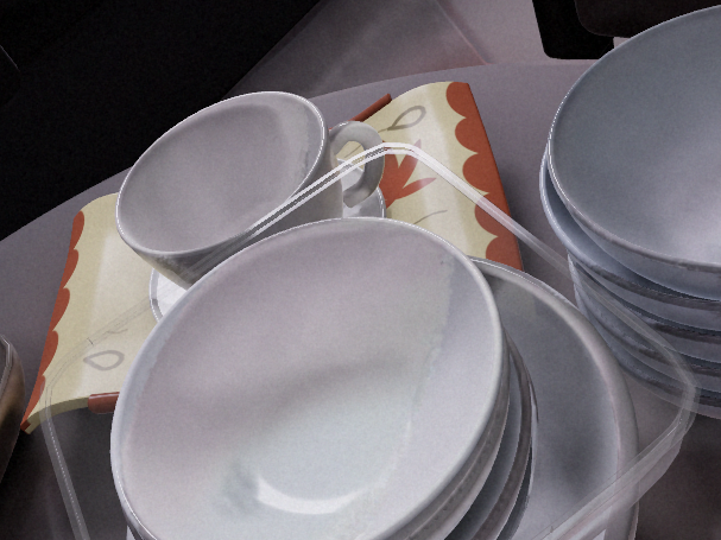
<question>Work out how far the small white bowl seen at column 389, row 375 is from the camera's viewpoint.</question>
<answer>245 mm</answer>
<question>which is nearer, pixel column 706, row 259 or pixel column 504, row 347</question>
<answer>Pixel column 504, row 347</answer>
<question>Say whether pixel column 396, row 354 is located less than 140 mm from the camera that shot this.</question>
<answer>No</answer>
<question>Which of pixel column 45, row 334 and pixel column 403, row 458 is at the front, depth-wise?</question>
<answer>Pixel column 403, row 458</answer>
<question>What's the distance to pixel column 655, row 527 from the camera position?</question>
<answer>284 mm</answer>
